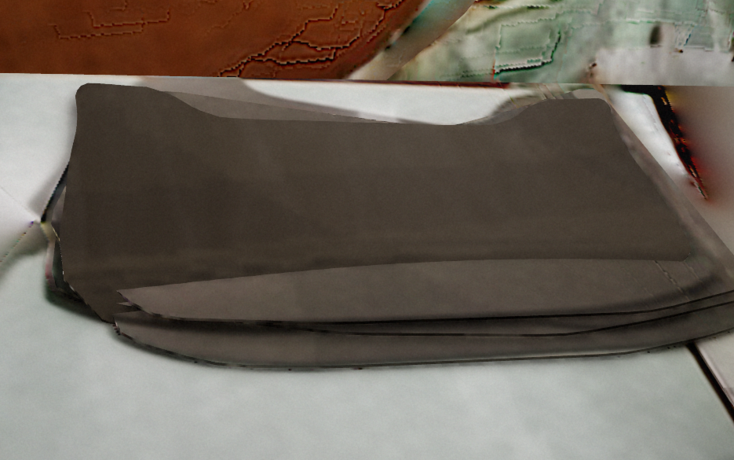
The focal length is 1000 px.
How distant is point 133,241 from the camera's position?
43.5 centimetres

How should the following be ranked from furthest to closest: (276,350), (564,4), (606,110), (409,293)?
(564,4)
(606,110)
(409,293)
(276,350)

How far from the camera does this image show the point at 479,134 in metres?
0.547

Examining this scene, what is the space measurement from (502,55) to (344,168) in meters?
0.382

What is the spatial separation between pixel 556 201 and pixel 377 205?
9.3 cm

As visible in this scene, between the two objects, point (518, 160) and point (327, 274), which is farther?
point (518, 160)

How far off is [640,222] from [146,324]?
0.810ft

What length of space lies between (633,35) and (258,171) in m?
0.430

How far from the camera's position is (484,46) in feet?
2.791

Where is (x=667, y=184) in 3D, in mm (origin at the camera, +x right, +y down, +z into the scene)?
(159, -24, 534)

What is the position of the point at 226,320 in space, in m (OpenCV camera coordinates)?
(-0.057, 0.037, 0.406)

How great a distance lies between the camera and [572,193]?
0.511 m

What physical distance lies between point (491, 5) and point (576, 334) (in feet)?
1.577

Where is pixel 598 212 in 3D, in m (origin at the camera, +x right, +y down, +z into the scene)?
(0.115, -0.009, 0.500)

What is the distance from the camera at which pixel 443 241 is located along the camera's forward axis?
1.522ft

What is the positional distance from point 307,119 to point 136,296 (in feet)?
0.554

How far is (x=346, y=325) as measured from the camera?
415 millimetres

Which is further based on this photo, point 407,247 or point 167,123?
point 167,123

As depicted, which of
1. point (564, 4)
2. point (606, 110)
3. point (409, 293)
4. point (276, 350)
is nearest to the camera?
point (276, 350)

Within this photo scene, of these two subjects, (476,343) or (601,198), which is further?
(601,198)

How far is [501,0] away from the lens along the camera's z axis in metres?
0.847

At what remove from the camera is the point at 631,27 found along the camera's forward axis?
2.628ft

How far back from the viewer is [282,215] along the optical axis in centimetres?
46.4
